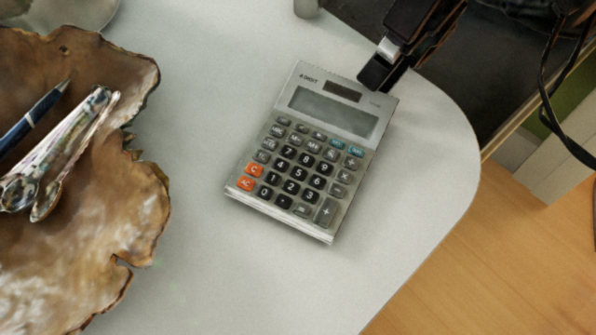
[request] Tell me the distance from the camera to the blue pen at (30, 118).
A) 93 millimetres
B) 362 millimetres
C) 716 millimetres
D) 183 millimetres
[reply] B)
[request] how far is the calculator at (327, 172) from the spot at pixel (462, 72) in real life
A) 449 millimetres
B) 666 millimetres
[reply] A)
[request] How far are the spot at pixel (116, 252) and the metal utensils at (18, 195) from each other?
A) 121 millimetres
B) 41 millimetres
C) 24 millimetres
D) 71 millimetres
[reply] A)
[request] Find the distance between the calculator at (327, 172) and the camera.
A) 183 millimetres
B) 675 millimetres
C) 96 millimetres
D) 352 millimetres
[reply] D)
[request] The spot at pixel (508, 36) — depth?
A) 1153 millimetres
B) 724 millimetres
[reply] B)
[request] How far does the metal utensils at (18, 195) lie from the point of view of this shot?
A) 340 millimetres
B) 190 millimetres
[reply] A)
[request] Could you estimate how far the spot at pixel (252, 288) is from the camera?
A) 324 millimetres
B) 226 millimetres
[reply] A)
